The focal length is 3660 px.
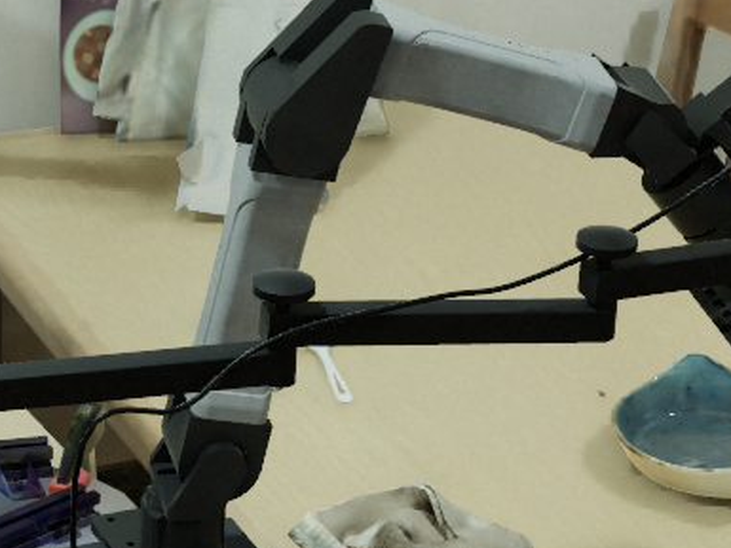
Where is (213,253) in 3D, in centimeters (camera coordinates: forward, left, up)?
(342.5, 14.2, 2.0)

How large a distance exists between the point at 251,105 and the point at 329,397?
2.139ft

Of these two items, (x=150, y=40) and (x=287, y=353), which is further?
(x=150, y=40)

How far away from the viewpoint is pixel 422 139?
3.694 metres

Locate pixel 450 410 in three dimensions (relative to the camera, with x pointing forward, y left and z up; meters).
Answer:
(3.157, -0.074, -0.118)

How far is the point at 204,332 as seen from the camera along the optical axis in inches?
102.96

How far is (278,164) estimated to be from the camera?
253.0 cm

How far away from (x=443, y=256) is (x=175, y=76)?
14.36 inches

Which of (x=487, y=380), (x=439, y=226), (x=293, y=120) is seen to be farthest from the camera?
(x=439, y=226)

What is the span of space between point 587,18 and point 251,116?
4.680 ft

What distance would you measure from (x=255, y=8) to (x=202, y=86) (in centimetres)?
10.0

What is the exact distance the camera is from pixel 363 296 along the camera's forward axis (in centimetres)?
335.4

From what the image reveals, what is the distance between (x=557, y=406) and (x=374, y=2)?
704 millimetres

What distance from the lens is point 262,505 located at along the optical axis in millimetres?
2989

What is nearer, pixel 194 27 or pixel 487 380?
pixel 487 380

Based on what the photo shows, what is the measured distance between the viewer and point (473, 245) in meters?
3.467

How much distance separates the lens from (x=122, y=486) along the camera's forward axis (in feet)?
12.098

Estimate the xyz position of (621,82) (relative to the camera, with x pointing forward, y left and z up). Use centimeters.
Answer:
(261.0, -18.3, 13.7)

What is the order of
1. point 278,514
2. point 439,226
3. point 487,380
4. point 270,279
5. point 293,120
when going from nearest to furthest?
point 270,279, point 293,120, point 278,514, point 487,380, point 439,226

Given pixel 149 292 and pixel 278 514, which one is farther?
pixel 149 292

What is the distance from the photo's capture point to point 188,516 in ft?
8.652

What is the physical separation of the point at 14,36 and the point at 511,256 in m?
0.574

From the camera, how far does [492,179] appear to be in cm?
361.1
